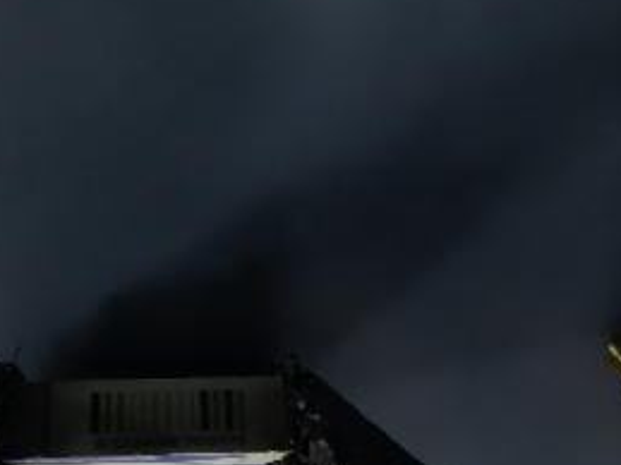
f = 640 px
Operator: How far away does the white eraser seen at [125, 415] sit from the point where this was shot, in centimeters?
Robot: 8.2 cm
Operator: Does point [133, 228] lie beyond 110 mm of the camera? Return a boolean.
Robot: false
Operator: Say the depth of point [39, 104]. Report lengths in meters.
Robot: 0.081 m
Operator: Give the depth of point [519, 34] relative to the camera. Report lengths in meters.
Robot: 0.093 m
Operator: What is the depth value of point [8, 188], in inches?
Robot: 3.3 in
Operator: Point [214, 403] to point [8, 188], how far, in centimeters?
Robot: 4.2 cm
